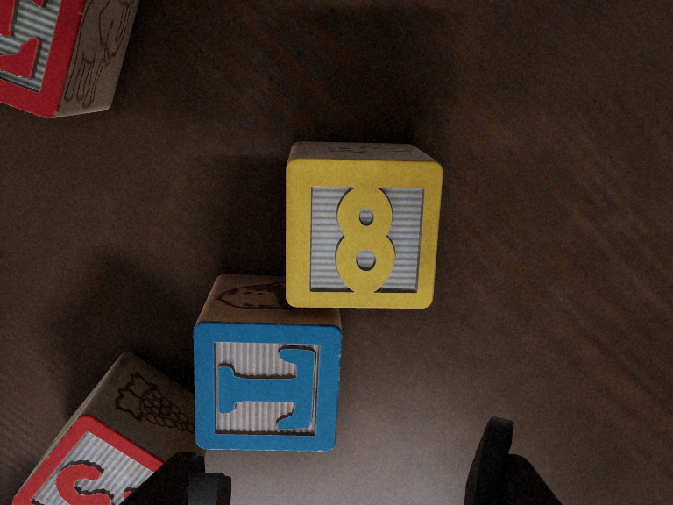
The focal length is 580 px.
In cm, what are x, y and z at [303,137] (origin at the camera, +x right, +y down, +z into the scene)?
(-0.8, -2.7, 13.7)

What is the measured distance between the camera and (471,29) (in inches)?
5.21

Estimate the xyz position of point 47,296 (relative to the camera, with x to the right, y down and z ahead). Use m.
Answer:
(-0.072, 0.011, 0.146)

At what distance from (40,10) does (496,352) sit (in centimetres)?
12.9

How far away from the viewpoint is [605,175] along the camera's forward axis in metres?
0.143

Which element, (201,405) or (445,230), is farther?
(445,230)

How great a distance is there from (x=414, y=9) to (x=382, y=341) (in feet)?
0.267

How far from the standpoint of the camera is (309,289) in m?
0.116

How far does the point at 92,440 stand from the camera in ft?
0.408

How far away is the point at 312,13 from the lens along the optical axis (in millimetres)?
130

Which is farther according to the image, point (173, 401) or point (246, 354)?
point (173, 401)

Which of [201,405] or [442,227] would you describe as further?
[442,227]

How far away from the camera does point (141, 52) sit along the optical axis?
0.428 ft

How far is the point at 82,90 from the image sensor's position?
0.369ft

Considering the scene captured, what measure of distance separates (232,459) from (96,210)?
0.076 metres

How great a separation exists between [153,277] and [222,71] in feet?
0.174

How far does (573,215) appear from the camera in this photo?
14.6 centimetres

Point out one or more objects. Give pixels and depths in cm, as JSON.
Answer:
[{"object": "letter block", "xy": [258, 369], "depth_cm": 12.2}]
